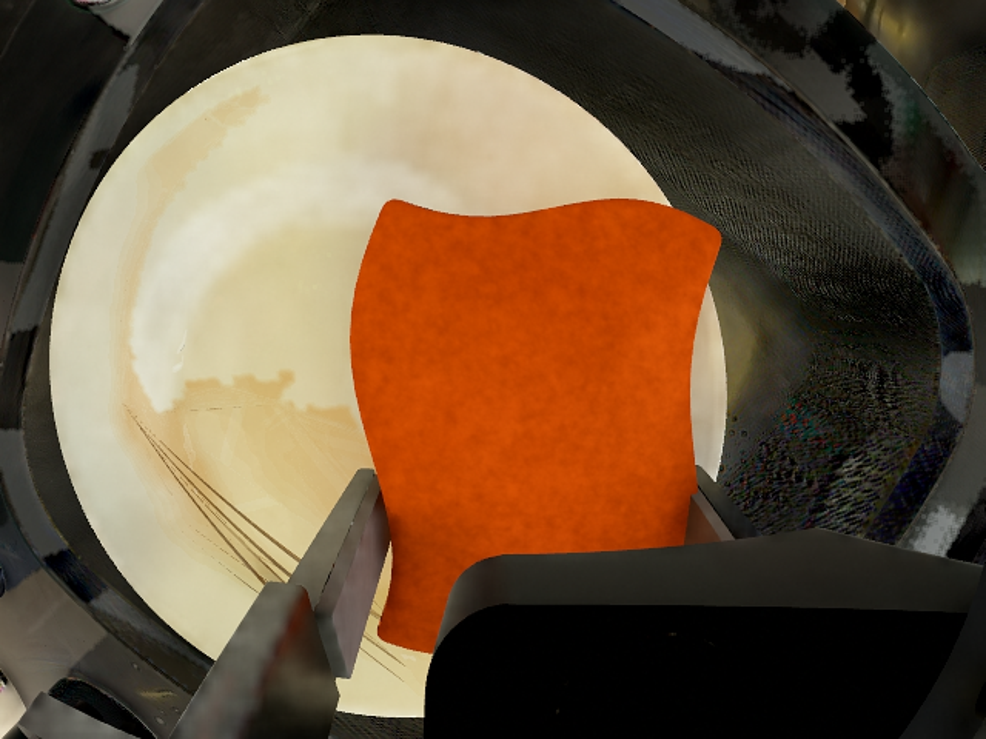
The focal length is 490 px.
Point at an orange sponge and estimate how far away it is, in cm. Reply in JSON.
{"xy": [515, 345], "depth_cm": 9.6}
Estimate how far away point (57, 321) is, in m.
0.14
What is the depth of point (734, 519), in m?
0.09
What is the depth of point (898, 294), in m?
0.17
